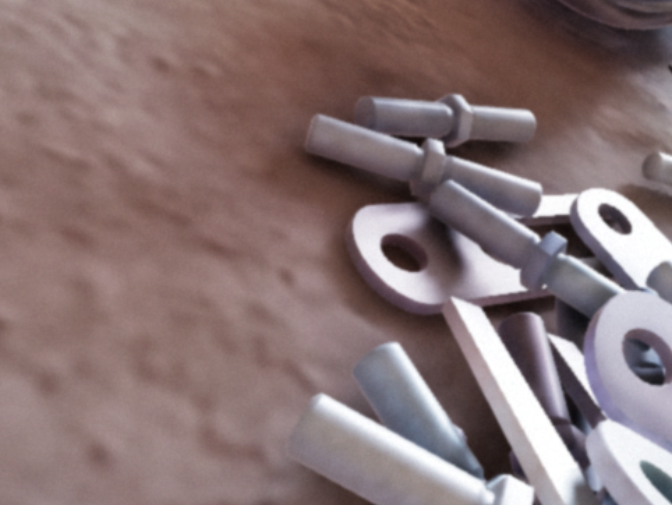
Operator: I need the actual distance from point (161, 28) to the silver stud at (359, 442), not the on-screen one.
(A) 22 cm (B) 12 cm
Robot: (B)
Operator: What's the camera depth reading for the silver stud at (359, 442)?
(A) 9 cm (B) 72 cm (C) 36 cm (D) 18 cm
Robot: (A)
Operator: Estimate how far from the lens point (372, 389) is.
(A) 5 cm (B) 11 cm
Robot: (B)
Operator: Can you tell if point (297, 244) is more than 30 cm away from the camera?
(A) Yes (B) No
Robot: (B)
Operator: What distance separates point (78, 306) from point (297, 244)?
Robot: 4 cm
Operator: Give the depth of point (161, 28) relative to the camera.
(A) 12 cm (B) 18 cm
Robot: (B)
